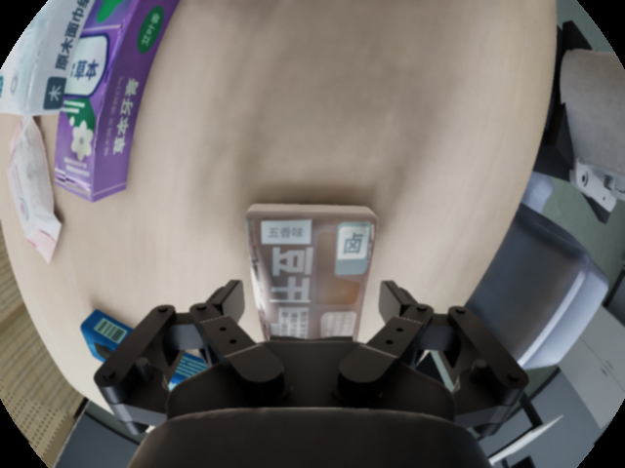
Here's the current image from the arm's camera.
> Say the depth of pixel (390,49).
12.4 centimetres
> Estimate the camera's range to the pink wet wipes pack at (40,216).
14.2 centimetres
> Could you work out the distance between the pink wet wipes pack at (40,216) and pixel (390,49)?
36.0 centimetres
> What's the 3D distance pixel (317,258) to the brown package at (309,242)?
1.3 centimetres
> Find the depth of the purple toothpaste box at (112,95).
10.0 centimetres
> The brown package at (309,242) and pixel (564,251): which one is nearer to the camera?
the brown package at (309,242)
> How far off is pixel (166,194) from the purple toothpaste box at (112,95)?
8.7 centimetres
